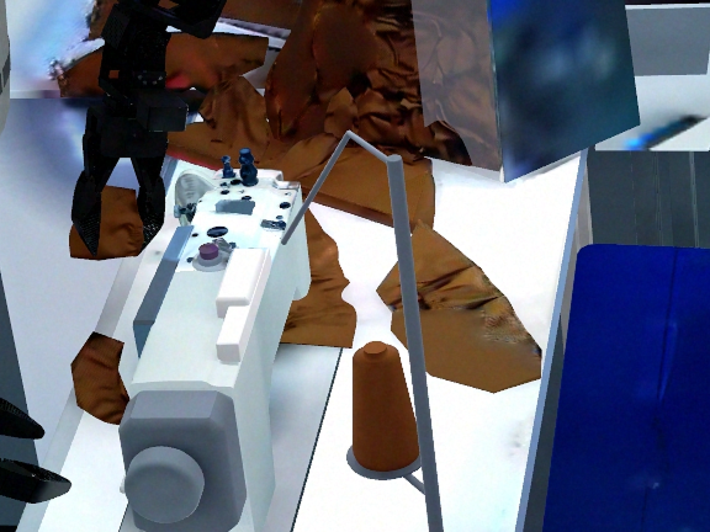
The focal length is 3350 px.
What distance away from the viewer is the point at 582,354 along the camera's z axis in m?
3.852

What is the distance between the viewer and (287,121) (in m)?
4.124

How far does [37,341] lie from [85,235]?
73.5 cm

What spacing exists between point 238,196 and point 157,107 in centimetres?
13.2

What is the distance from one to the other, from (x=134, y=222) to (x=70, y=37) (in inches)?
24.95

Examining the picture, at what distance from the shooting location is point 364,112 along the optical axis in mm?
4076

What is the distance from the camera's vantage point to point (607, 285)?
3974 mm

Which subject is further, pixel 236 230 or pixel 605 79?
pixel 605 79

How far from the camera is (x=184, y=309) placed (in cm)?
344.0

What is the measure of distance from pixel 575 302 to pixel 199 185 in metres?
0.541

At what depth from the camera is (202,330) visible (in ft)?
11.158

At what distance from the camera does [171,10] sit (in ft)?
12.415

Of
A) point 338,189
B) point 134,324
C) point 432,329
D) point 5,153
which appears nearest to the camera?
point 134,324

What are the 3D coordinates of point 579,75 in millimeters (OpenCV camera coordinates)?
(269, -228, 4005)

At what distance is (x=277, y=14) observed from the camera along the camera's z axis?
170.29 inches

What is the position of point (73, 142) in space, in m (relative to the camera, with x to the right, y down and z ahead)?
(-0.363, -0.160, 4.320)

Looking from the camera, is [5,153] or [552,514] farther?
[5,153]

